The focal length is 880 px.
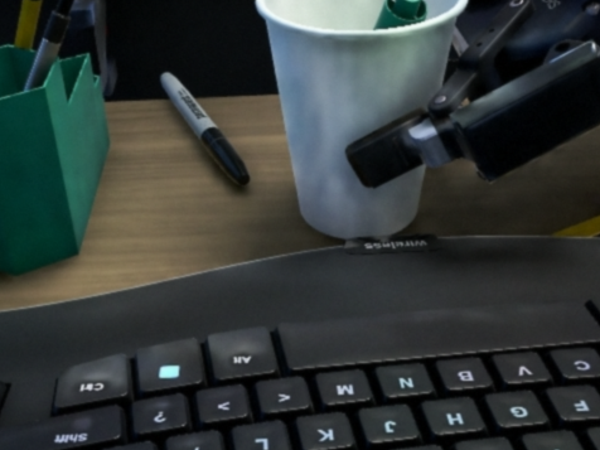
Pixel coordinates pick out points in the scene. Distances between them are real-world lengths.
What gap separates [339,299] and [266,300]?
2.8 cm

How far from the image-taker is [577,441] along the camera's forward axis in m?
0.250

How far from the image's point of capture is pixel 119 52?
28.33 inches

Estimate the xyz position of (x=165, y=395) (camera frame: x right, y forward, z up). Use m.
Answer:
(-0.042, 0.278, -0.054)

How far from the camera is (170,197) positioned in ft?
1.462

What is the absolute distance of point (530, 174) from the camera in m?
0.456

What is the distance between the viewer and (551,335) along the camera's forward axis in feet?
0.975

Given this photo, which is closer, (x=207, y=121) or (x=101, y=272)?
(x=101, y=272)

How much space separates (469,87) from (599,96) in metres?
0.049

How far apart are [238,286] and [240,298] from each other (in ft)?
0.035

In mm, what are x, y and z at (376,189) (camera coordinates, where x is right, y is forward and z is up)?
(34, 392, 16)

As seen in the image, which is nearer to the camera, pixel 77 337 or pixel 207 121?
pixel 77 337

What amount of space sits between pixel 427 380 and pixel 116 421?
0.316 ft

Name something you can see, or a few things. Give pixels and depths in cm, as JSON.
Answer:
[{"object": "marker", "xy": [190, 109], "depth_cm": 49.9}, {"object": "green pen holder", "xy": [25, 204], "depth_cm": 37.9}]

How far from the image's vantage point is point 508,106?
13.08 inches

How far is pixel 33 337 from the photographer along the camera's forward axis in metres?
0.321

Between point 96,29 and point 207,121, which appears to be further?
point 96,29

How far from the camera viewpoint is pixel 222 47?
0.715 metres
